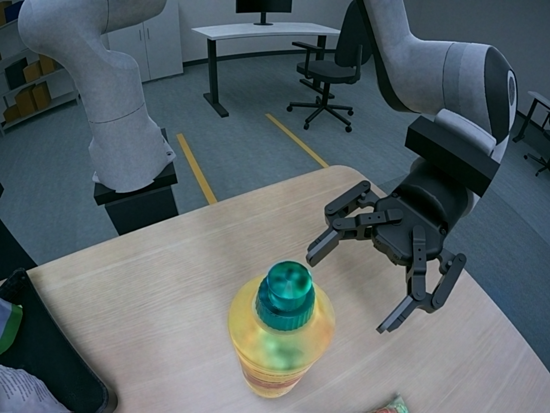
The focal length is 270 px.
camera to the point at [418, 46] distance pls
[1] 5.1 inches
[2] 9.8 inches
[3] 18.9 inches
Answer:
2
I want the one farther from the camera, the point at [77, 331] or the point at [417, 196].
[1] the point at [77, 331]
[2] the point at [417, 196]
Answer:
1
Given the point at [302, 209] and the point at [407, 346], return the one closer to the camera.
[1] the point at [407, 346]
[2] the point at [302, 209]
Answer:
1
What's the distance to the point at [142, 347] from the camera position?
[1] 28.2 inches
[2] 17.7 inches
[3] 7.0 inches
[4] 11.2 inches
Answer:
4
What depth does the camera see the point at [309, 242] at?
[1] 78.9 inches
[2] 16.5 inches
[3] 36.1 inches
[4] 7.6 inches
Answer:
2
